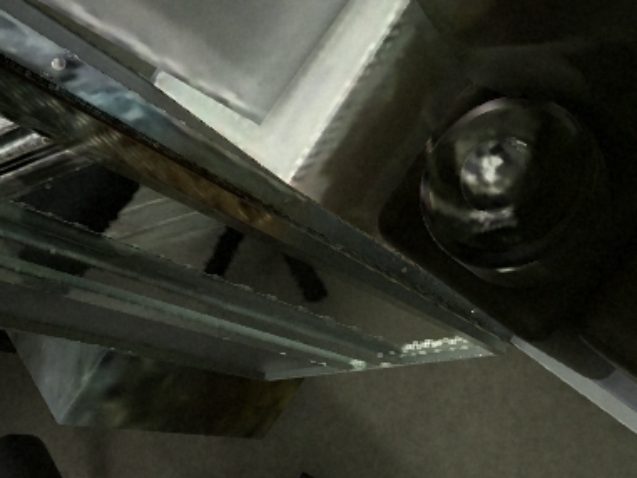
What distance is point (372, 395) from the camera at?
43.9 inches.
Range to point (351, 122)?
10.4 inches.
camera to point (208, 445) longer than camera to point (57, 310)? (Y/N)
Y.
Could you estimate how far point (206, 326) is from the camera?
27.2 inches.
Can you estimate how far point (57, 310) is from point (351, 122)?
20.6 inches.
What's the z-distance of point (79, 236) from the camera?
19.0 inches.
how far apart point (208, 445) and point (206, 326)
27.5 inches.
